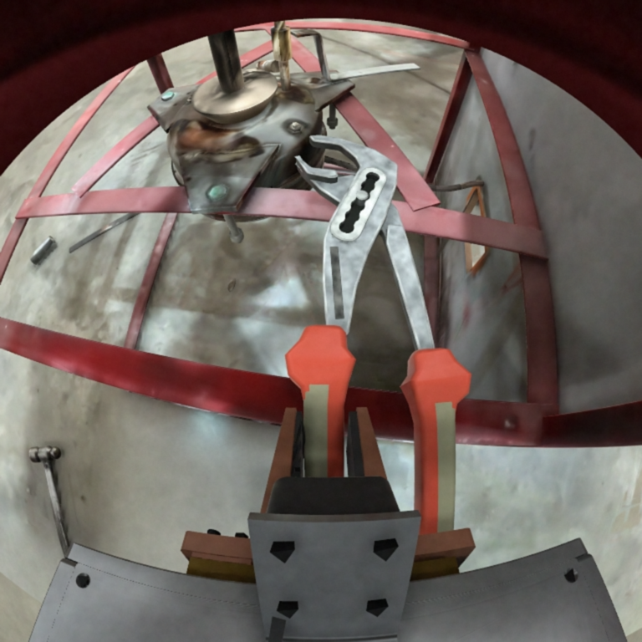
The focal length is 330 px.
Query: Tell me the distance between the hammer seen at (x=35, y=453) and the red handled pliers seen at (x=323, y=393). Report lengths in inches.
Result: 29.6 inches.
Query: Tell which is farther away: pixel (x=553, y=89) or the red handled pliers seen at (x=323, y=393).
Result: Pixel (x=553, y=89).
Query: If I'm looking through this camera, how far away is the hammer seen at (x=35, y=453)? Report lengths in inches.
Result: 19.3 inches.
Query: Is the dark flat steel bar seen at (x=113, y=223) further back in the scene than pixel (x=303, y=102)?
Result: Yes.
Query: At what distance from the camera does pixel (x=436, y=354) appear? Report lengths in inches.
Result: 5.8 inches.
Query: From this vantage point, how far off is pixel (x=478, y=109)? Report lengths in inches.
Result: 15.5 inches.
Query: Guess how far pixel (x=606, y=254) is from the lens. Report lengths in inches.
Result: 6.5 inches.
